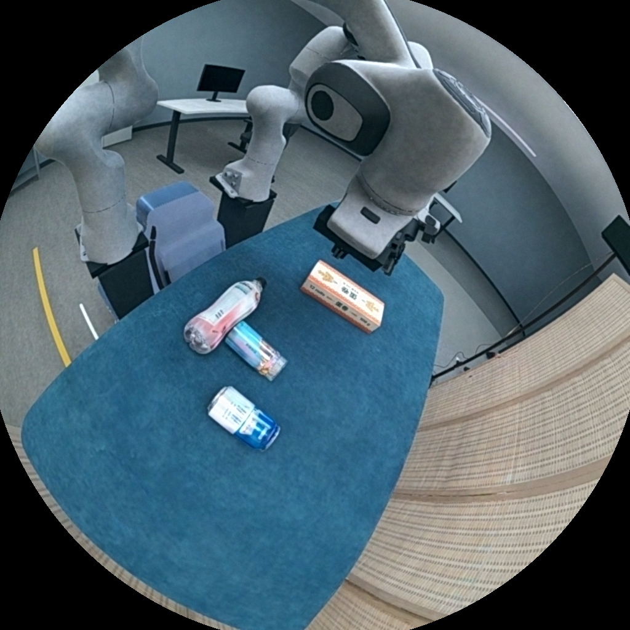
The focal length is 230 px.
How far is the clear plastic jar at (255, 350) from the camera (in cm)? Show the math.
Actual span ≈ 10.0 cm
Edges: (231, 329), (272, 365)
Span in pixels = √((272 - 231)² + (365 - 329)²) = 55 px
Depth = focal length · actual span / span in pixels = 230 · 10.0 / 55 = 41.8 cm
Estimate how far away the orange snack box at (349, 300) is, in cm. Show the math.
Actual span ≈ 22.2 cm
Edges: (309, 274), (380, 320)
Span in pixels = √((380 - 309)² + (320 - 274)²) = 85 px
Depth = focal length · actual span / span in pixels = 230 · 22.2 / 85 = 60.1 cm
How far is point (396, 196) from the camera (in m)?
0.189
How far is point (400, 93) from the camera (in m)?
0.104
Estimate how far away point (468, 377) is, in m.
1.261
